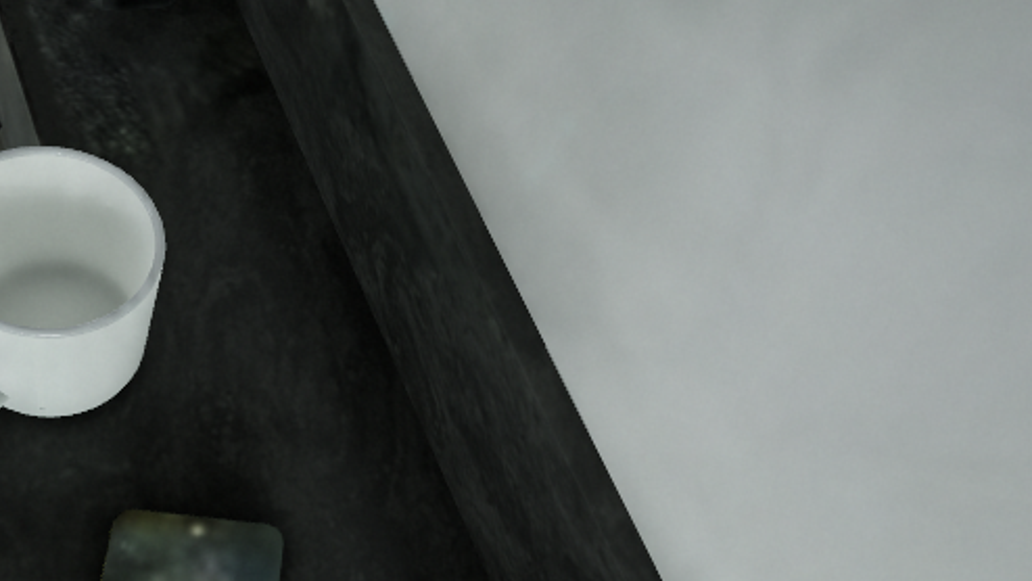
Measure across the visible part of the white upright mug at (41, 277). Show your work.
Real size ~ 10.8 cm
Edge pixels: (35, 415), (48, 146)
Size in the image = sqrt((48 - 35)**2 + (415 - 146)**2) = 269 px
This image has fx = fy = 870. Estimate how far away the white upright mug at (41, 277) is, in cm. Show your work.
Depth = focal length * real size / size in the image = 870 * 10.8 / 269 = 34.9 cm
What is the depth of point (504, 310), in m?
0.347
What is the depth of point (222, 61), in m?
0.483
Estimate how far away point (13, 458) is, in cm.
35.6
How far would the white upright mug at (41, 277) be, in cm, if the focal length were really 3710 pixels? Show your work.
Depth = focal length * real size / size in the image = 3710 * 10.8 / 269 = 149.0 cm
